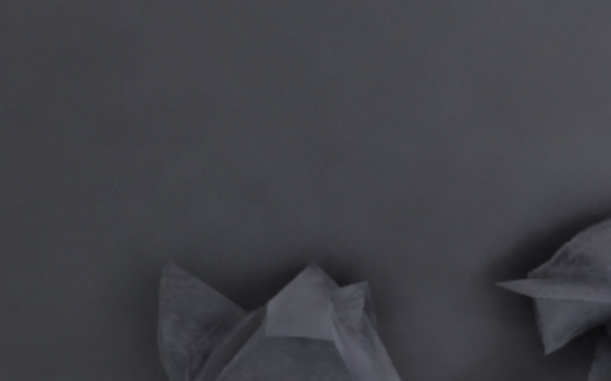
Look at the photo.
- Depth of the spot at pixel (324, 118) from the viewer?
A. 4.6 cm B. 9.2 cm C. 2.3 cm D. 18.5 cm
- D
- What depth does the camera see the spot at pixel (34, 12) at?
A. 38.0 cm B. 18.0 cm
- B
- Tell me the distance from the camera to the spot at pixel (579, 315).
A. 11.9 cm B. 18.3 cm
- B
